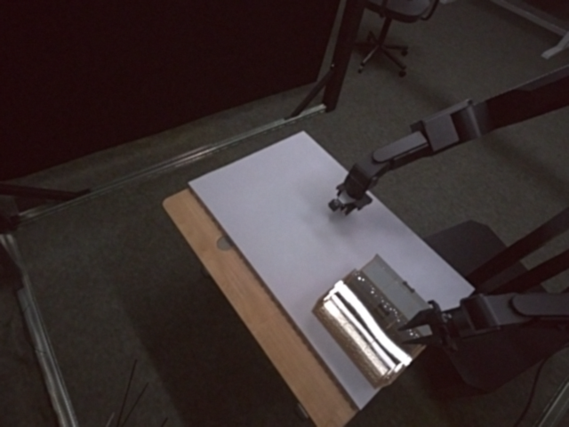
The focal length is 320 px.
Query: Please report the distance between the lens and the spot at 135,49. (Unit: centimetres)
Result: ~139cm
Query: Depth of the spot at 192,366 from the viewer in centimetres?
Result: ~127cm
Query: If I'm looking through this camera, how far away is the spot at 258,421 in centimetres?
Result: ~119cm
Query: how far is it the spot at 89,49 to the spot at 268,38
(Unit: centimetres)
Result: ~92cm
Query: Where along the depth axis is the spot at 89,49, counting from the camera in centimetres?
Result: ~128cm
